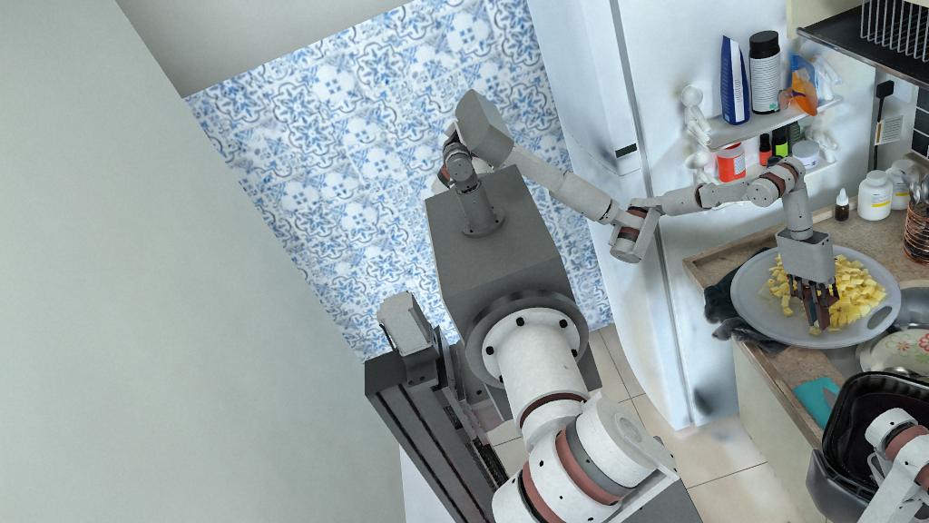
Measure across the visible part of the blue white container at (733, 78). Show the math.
Actual span ≈ 18.9 cm
Endpoints: (731, 39), (736, 125)
Apparent span = √((736 − 731)² + (125 − 39)²) = 86 px
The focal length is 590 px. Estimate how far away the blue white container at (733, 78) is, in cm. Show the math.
Depth = focal length × actual span / apparent span = 590 × 18.9 / 86 = 129.7 cm
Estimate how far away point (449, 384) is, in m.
0.96
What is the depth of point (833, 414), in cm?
97.9
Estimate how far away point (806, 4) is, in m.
1.17
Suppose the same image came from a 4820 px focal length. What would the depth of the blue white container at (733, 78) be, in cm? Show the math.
Depth = focal length × actual span / apparent span = 4820 × 18.9 / 86 = 1059.3 cm
